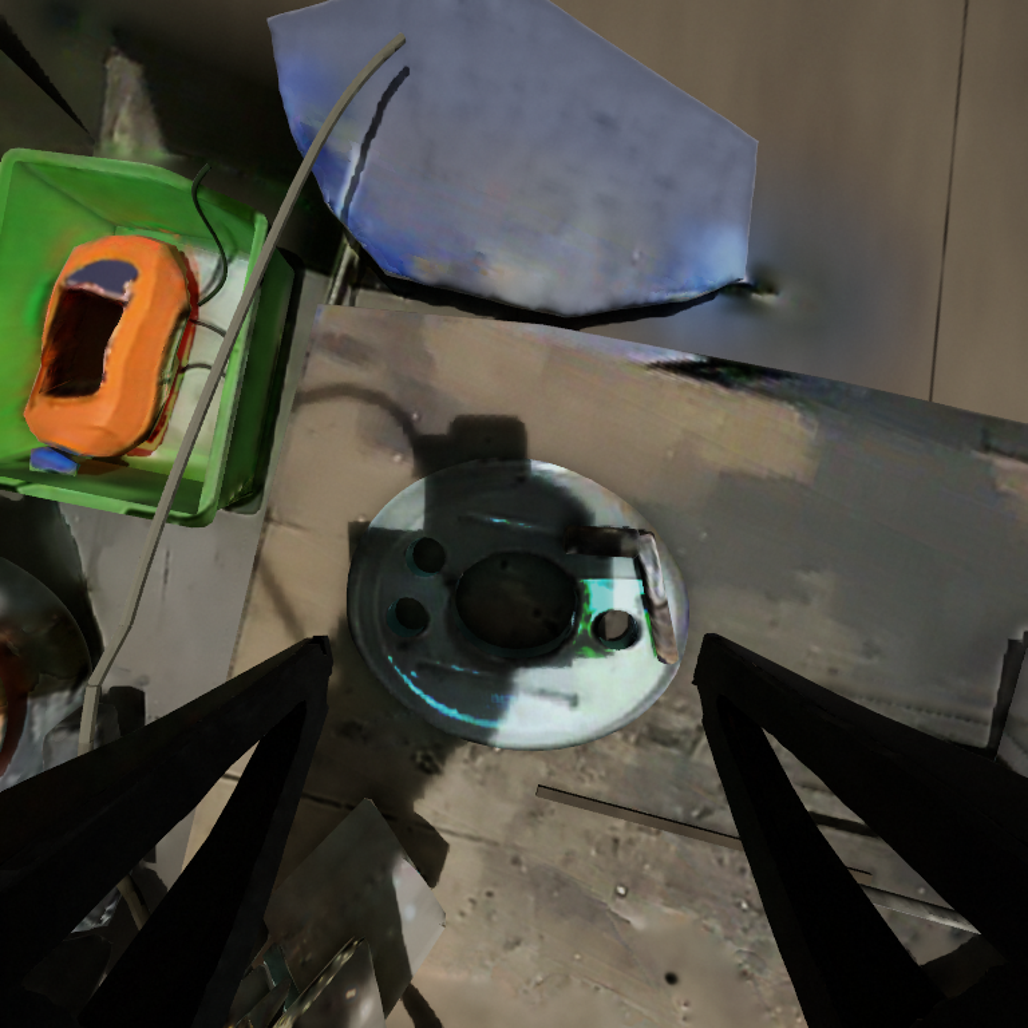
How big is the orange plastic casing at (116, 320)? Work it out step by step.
Physical size ≈ 25.5 cm
Edge pixels: (86, 456), (136, 234)
Apparent size = sqrt((136 - 86)^2 + (456 - 234)^2) = 228 px
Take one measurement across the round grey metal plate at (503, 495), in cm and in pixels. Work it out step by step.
Physical size ≈ 19.2 cm
Edge pixels: (375, 516), (661, 695)
Apparent size = sqrt((661 - 375)^2 + (695 - 516)^2) = 337 px
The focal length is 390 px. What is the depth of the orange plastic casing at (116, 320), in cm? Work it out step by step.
Distance from the camera = focal length * physical size / apparent size = 390 * 25.5 / 228 = 43.6 cm
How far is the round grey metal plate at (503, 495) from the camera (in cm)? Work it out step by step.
Distance from the camera = focal length * physical size / apparent size = 390 * 19.2 / 337 = 22.2 cm
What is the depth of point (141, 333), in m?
0.436
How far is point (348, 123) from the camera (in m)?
0.377
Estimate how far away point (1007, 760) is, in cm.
22.5
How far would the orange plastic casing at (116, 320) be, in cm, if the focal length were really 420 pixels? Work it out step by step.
Distance from the camera = focal length * physical size / apparent size = 420 * 25.5 / 228 = 47.0 cm
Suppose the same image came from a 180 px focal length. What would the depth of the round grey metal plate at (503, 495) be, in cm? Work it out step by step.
Distance from the camera = focal length * physical size / apparent size = 180 * 19.2 / 337 = 10.3 cm
